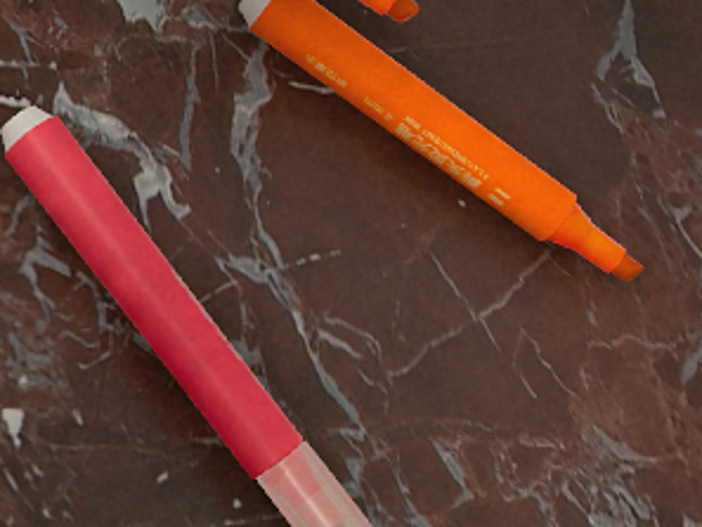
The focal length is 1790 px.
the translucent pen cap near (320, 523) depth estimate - 39.8 cm
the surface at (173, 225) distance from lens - 42.5 cm
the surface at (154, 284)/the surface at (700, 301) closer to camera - The surface at (154, 284)
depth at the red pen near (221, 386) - 39.9 cm
